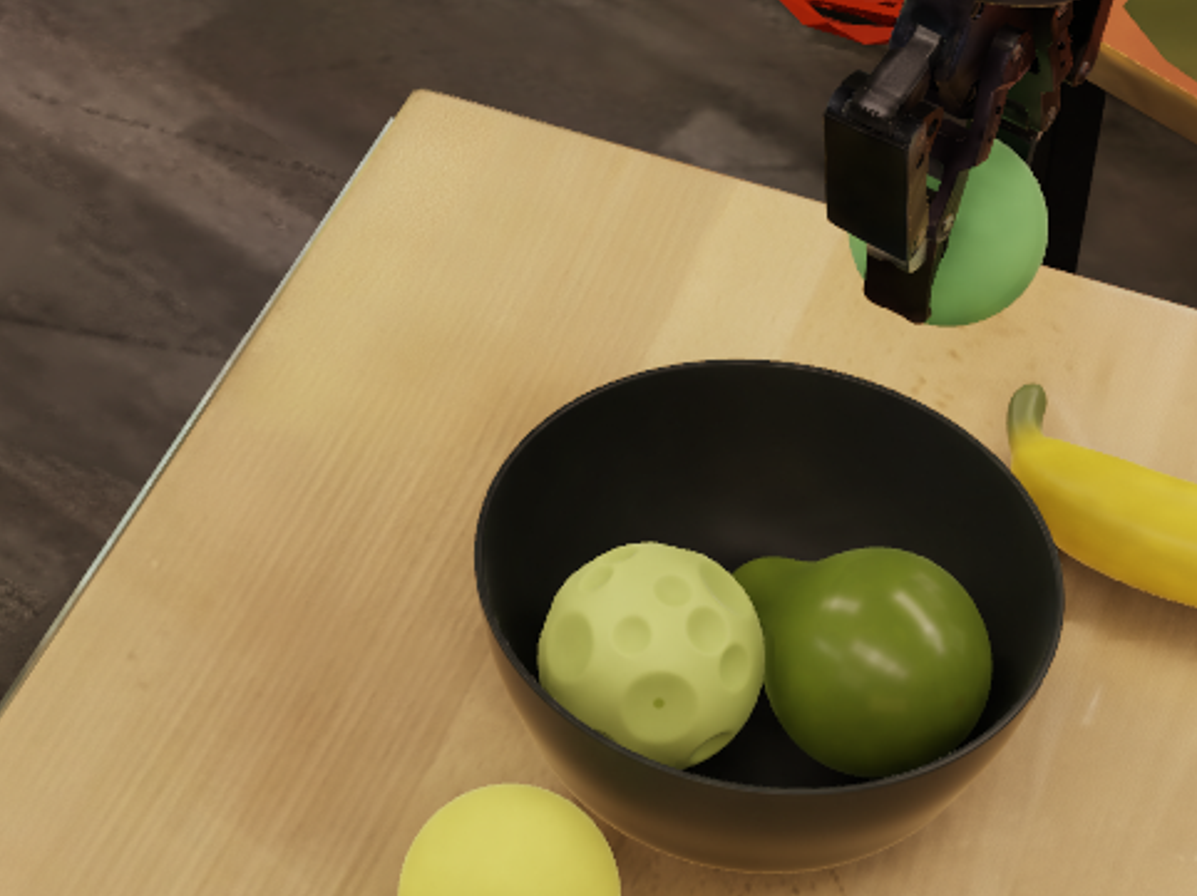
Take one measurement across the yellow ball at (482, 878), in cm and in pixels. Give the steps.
Real size ≈ 5.8 cm
Opposite edges: (399, 878), (617, 878)
Size in the image = 617 - 399 = 218 px
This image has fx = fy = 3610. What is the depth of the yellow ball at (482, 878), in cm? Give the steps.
Distance = focal length · real size / size in the image = 3610 · 5.8 / 218 = 96.0 cm
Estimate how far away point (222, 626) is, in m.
1.09
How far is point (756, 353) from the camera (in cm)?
120.3
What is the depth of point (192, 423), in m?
1.16
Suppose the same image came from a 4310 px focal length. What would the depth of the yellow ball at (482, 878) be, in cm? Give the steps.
Distance = focal length · real size / size in the image = 4310 · 5.8 / 218 = 114.7 cm
